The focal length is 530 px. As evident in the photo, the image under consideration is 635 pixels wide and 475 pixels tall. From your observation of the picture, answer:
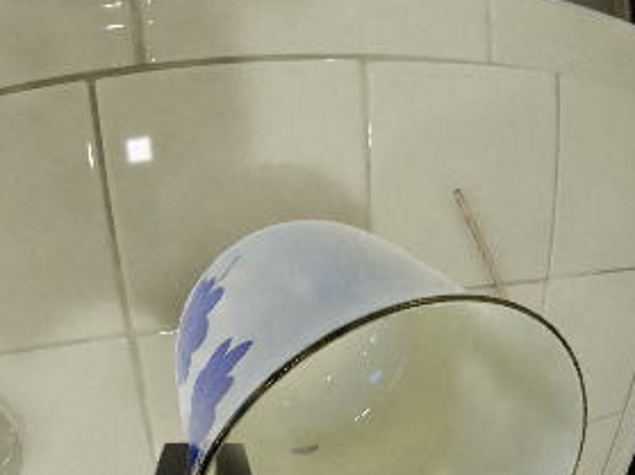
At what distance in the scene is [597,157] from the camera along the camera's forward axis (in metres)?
0.273

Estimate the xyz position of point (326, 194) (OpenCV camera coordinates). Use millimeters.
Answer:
(4, -19, 229)

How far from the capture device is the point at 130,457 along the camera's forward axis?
229 mm

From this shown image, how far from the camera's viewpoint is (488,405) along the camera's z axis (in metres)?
0.135

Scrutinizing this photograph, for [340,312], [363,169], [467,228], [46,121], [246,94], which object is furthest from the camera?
[467,228]

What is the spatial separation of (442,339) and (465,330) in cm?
1.9

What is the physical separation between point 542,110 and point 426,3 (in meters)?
0.082

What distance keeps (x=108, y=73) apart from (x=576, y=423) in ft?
0.633

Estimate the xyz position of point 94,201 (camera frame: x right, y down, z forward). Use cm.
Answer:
(-8.8, -1.7, 19.8)

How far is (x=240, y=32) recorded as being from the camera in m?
0.202

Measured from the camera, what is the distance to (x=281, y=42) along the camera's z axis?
208mm

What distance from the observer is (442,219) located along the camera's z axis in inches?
9.84

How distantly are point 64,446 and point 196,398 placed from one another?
15.9 cm

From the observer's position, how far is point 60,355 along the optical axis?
20.7cm

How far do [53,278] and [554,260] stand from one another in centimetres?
25.5

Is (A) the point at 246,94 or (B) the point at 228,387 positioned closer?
(B) the point at 228,387

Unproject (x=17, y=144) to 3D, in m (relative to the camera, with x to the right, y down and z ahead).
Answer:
(-0.115, -0.042, 0.183)

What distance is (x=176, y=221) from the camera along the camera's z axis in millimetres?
211

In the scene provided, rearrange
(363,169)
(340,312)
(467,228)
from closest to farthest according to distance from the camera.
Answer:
(340,312), (363,169), (467,228)

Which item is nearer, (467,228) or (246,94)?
(246,94)

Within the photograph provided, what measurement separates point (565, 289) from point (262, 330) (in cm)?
24.6

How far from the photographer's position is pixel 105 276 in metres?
0.206

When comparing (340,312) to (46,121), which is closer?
(340,312)
